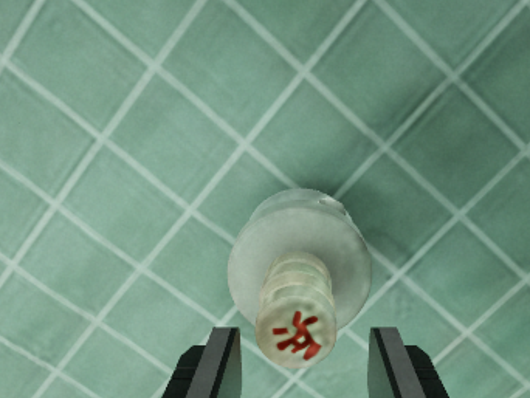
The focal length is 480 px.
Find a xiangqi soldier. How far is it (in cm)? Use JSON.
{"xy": [289, 330], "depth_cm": 14.4}
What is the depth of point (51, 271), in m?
0.231
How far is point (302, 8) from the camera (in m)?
0.191
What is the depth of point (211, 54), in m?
0.197
